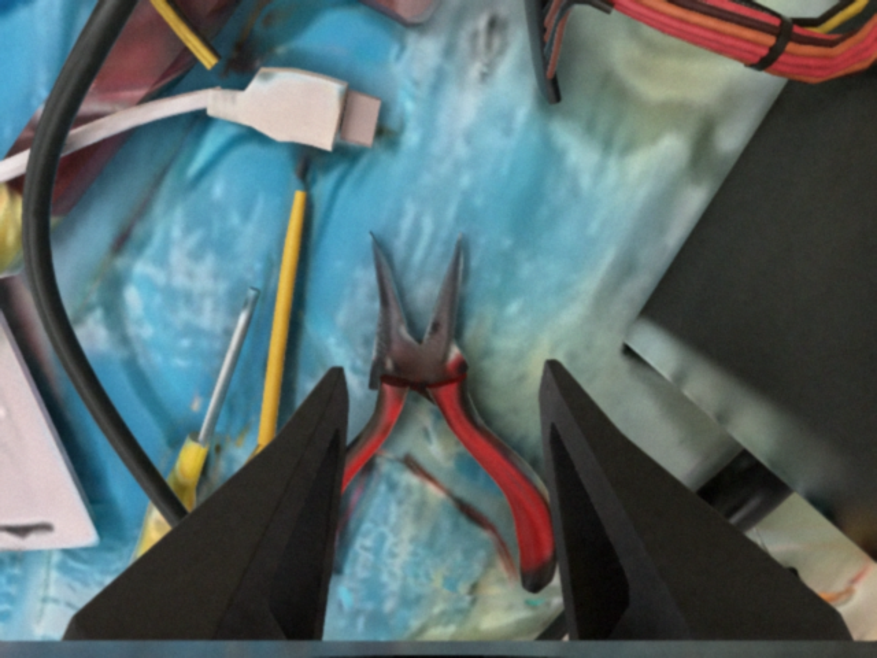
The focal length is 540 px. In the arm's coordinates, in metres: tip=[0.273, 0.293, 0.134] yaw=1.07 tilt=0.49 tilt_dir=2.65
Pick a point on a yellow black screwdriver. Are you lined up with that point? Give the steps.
Yellow black screwdriver: pixel (265, 427)
Where the gripper would land: (442, 331)
Error right in the picture ≈ -0.060 m
Error up in the picture ≈ -0.033 m
Picture right, in the arm's axes = (cos(yaw), sin(yaw)) = (cos(1.07), sin(1.07)) = (0.480, 0.877)
Picture up, in the arm's axes = (-sin(yaw), cos(yaw)) = (-0.877, 0.480)
Move = error right × picture right + error up × picture up = -0.060 × (0.480, 0.877) + (-0.033) × (-0.877, 0.480) = (0.000, -0.068) m
Target = tip + move = (0.273, 0.293) + (0.000, -0.068) = (0.273, 0.225) m
Distance to move = √(0.000² + (-0.068)²) = 0.068 m
Lined up (within 0.02 m)? 0.068 ≥ 0.02, so no
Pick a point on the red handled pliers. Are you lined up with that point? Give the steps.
Red handled pliers: pixel (389, 376)
Where the gripper would land: (442, 331)
Error right in the picture ≈ -0.017 m
Error up in the picture ≈ -0.016 m
Picture right, in the arm's axes = (cos(yaw), sin(yaw)) = (cos(1.07), sin(1.07)) = (0.480, 0.877)
Picture up, in the arm's axes = (-sin(yaw), cos(yaw)) = (-0.877, 0.480)
Move = error right × picture right + error up × picture up = -0.017 × (0.480, 0.877) + (-0.016) × (-0.877, 0.480) = (0.006, -0.023) m
Target = tip + move = (0.273, 0.293) + (0.006, -0.023) = (0.279, 0.270) m
Distance to move = √(0.006² + (-0.023)²) = 0.024 m
Lined up (within 0.02 m)? 0.024 ≥ 0.02, so no
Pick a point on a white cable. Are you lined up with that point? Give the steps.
White cable: pixel (287, 117)
Where the gripper would land: (442, 331)
Error right in the picture ≈ -0.045 m
Error up in the picture ≈ 0.065 m
Picture right, in the arm's axes = (cos(yaw), sin(yaw)) = (cos(1.07), sin(1.07)) = (0.480, 0.877)
Picture up, in the arm's axes = (-sin(yaw), cos(yaw)) = (-0.877, 0.480)
Move = error right × picture right + error up × picture up = -0.045 × (0.480, 0.877) + 0.065 × (-0.877, 0.480) = (-0.079, -0.008) m
Target = tip + move = (0.273, 0.293) + (-0.079, -0.008) = (0.194, 0.285) m
Distance to move = √((-0.079)² + (-0.008)²) = 0.079 m
Lined up (within 0.02 m)? 0.079 ≥ 0.02, so no
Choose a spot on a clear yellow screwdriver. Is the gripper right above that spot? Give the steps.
Clear yellow screwdriver: pixel (193, 446)
Where the gripper would land: (442, 331)
Error right in the picture ≈ -0.084 m
Error up in the picture ≈ -0.039 m
Picture right, in the arm's axes = (cos(yaw), sin(yaw)) = (cos(1.07), sin(1.07)) = (0.480, 0.877)
Picture up, in the arm's axes = (-sin(yaw), cos(yaw)) = (-0.877, 0.480)
Move = error right × picture right + error up × picture up = -0.084 × (0.480, 0.877) + (-0.039) × (-0.877, 0.480) = (-0.006, -0.092) m
Target = tip + move = (0.273, 0.293) + (-0.006, -0.092) = (0.267, 0.201) m
Distance to move = √((-0.006)² + (-0.092)²) = 0.092 m
Lined up (within 0.02 m)? 0.092 ≥ 0.02, so no
